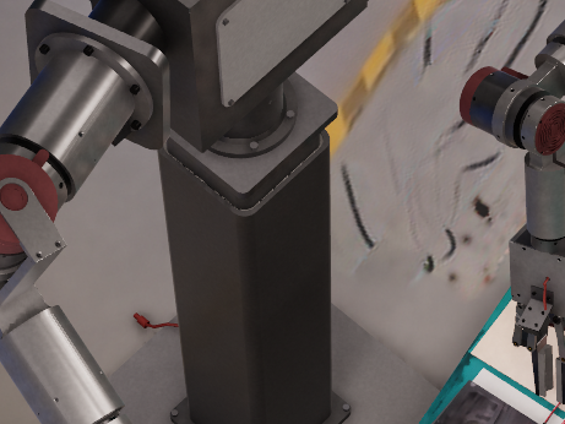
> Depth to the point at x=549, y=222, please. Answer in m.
2.63
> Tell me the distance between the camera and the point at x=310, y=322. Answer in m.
3.35
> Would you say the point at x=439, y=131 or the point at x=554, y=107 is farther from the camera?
point at x=439, y=131
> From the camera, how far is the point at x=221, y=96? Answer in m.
2.70
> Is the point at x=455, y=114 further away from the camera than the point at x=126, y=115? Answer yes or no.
Yes.
